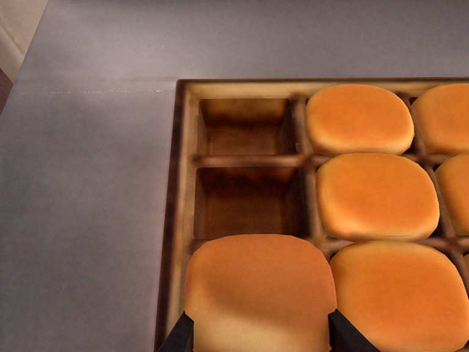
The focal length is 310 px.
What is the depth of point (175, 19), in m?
0.229
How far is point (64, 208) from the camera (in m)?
0.162
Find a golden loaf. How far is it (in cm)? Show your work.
Position in the image: (392, 201)
Edges: (317, 198), (437, 197)
Span in the image = √((437 - 317)² + (198 - 197)²) = 120 px
Physical span ≈ 5.9 cm
Depth = focal length × physical span / span in the image = 310 × 5.9 / 120 = 15.2 cm
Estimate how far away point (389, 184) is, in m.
0.153
